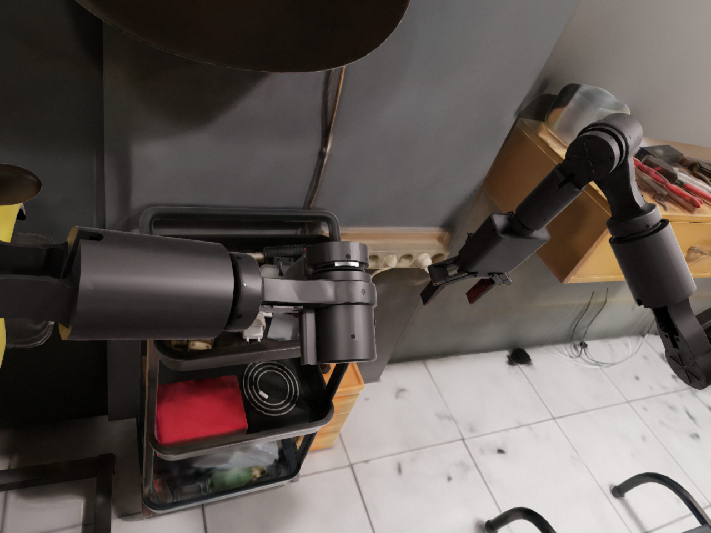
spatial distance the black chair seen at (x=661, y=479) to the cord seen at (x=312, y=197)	1.3 m
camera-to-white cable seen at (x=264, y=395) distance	1.1 m
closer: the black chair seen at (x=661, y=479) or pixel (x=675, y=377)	the black chair seen at (x=661, y=479)
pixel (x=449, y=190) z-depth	1.1 m
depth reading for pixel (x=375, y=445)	1.4 m
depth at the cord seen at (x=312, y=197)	1.0 m
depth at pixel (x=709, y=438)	1.9 m
